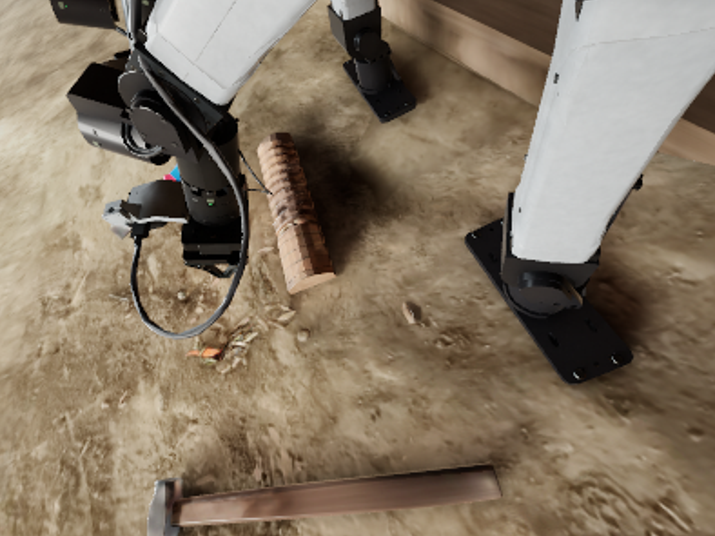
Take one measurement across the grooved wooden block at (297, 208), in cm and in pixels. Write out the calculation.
Physical size ~ 7.3 cm
Edges: (272, 216), (313, 204)
Apparent size = sqrt((313 - 272)**2 + (216 - 204)**2) = 43 px
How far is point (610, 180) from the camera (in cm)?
18.2
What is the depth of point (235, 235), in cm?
34.5
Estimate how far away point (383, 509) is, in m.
0.318
